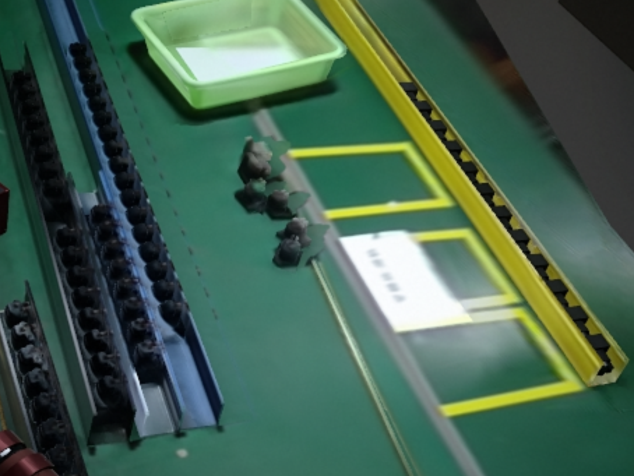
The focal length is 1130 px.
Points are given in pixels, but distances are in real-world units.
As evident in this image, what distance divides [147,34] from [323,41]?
1.246 feet

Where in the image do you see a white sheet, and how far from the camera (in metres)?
(398, 281), 1.901 metres

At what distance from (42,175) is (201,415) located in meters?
0.491

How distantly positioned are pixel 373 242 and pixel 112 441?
2.131 feet

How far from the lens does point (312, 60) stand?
2.168 metres

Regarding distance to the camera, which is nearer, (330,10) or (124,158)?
(124,158)

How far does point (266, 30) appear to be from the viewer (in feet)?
7.874

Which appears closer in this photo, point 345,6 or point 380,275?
point 380,275

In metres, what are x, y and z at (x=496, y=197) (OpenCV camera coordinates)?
(0.331, -0.075, 2.096)

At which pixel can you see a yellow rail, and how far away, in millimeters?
(386, 81), 2306 millimeters

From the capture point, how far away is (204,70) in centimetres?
222.1

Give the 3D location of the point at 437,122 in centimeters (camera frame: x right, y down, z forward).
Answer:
(23.7, -22.7, 222.1)

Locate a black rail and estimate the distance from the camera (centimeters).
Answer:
(97, 374), 151.7 centimeters

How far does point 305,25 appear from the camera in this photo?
232.1cm

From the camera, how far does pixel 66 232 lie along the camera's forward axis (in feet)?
5.536

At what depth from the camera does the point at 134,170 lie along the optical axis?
1.879 meters

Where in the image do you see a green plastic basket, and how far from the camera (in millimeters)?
(254,20), 2373 millimeters

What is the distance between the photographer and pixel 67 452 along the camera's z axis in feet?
4.565

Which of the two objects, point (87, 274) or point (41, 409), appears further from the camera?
point (87, 274)

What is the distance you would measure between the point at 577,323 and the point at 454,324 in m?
0.206

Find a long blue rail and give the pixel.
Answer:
[102, 119]

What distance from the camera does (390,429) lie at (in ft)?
5.394
